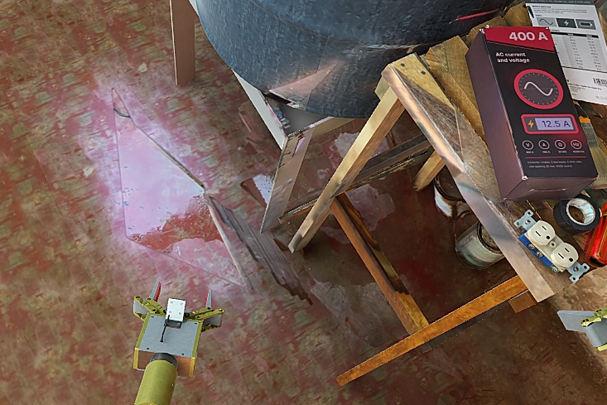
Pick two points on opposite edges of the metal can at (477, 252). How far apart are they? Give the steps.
True size ≈ 11.3 cm
Edge pixels: (461, 233), (488, 266)
Apparent size = √((488 - 461)² + (266 - 233)²) = 43 px
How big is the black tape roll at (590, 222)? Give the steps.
True size ≈ 5.8 cm
Edge pixels: (555, 222), (598, 208)
Apparent size = √((598 - 555)² + (222 - 208)²) = 45 px
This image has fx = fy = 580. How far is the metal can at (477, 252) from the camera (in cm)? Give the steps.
Distance from the camera = focal length × true size / apparent size = 580 × 11.3 / 43 = 152.4 cm
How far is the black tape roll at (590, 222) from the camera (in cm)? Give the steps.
Distance from the camera = focal length × true size / apparent size = 580 × 5.8 / 45 = 74.8 cm
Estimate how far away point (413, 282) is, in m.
1.566
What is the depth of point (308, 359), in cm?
147.6
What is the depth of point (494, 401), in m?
1.469
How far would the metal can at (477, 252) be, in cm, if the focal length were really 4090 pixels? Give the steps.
Distance from the camera = focal length × true size / apparent size = 4090 × 11.3 / 43 = 1074.8 cm
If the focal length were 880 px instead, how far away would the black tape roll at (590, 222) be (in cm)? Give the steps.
Distance from the camera = focal length × true size / apparent size = 880 × 5.8 / 45 = 113.4 cm
